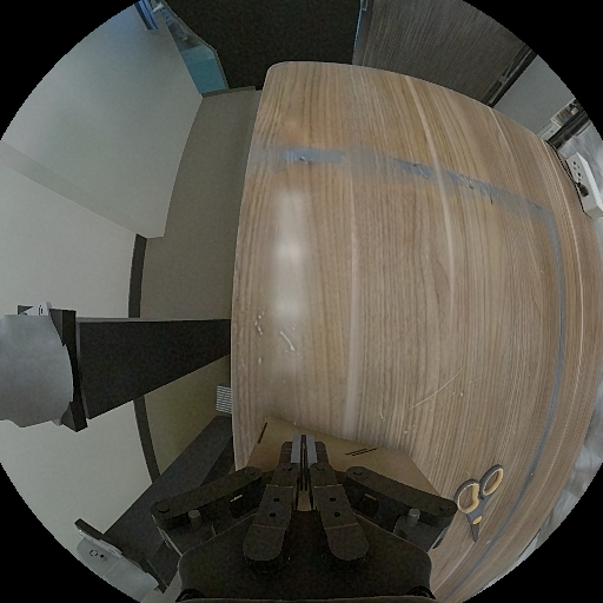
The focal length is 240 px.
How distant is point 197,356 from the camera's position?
1.973 feet

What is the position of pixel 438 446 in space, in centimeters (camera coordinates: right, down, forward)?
(15.2, 16.1, 19.5)

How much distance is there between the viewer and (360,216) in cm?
21.2

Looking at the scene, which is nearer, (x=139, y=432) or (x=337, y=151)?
(x=337, y=151)

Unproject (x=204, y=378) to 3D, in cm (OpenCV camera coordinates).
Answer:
(-48.3, 38.4, 106.1)

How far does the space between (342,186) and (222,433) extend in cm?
101.2

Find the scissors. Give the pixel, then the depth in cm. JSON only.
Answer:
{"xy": [476, 485], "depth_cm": 18.0}

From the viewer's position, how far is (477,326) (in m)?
0.203

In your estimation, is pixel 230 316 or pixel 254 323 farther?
pixel 230 316

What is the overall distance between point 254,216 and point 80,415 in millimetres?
358

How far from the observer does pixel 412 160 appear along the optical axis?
0.216 meters

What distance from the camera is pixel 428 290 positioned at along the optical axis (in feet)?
0.677

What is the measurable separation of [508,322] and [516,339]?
0.096 ft

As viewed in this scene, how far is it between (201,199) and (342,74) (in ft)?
3.602

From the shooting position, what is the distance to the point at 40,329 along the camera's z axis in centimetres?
16.5

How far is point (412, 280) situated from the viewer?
0.207m

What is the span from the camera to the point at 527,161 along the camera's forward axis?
0.215m

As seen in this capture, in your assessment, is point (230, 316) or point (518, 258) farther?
point (230, 316)
